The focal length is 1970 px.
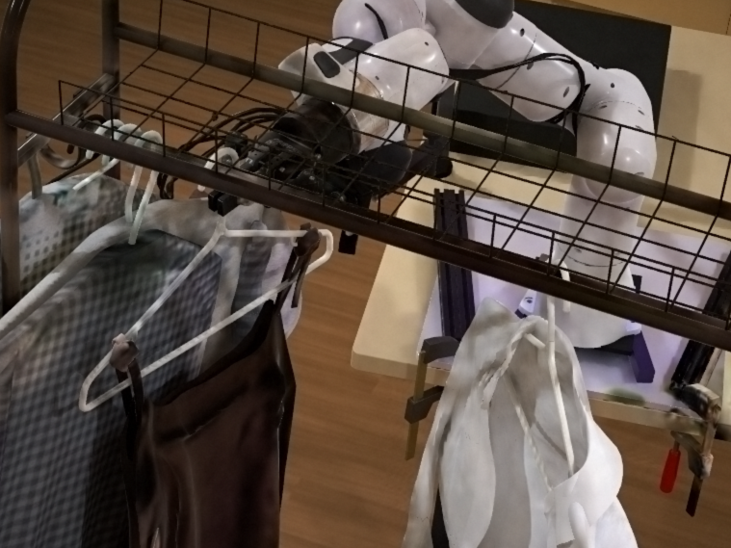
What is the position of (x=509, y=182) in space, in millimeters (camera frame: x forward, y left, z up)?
(3358, -245, 156)

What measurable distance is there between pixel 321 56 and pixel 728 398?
1.084m

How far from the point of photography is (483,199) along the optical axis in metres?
3.286

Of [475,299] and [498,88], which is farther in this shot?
[475,299]

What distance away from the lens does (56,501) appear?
2.145m

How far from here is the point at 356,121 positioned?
83.73 inches

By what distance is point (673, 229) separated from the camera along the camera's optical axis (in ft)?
10.790

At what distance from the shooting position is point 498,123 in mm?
3366

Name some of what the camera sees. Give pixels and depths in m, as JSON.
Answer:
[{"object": "dark brown dress", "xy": [190, 440], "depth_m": 2.223}]

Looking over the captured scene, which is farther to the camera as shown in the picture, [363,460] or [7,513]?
[363,460]

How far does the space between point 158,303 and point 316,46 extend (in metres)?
0.331

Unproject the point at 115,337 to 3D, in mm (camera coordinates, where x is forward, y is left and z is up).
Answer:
(2109, 267, -68)

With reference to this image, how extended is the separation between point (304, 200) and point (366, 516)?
6.392 feet

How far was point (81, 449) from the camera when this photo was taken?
2143 millimetres

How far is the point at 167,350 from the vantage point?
2.224 m

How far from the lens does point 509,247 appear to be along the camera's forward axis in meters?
3.181

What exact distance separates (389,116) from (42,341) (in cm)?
42.0

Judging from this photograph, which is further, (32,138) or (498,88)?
(498,88)
